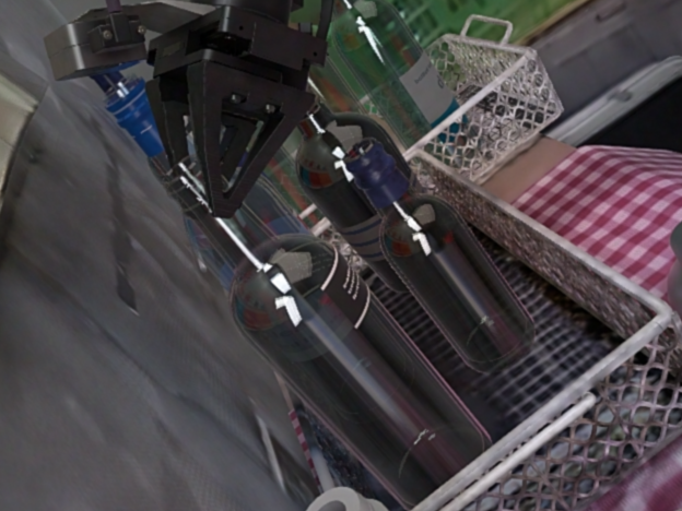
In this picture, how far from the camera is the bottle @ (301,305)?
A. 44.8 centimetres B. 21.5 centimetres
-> A
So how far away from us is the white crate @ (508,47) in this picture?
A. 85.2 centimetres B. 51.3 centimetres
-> A
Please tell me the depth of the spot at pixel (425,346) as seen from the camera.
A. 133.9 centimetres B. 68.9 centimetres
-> B
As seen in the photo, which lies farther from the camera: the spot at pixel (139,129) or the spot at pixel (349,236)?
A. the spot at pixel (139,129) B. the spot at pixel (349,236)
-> B
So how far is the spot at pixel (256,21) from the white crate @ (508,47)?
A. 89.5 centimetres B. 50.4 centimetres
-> B
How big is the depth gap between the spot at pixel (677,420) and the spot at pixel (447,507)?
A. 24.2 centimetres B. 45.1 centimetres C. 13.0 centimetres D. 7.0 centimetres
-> D
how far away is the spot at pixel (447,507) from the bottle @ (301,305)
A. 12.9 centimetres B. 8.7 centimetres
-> A
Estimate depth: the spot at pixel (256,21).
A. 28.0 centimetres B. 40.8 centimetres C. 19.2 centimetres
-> B
